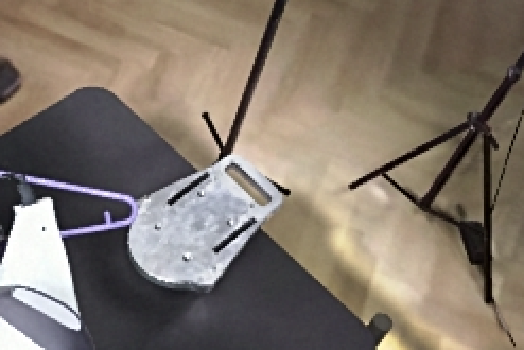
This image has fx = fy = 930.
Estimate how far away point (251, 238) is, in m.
1.555
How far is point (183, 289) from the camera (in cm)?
148.6
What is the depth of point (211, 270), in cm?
146.3
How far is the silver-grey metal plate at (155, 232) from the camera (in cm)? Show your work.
Actual span ≈ 17.0 cm
Opposite edges: (160, 189), (238, 254)
Apparent span = √((238 - 160)² + (254 - 189)²) = 102 px
Depth = focal length × actual span / apparent span = 930 × 17.0 / 102 = 155.0 cm
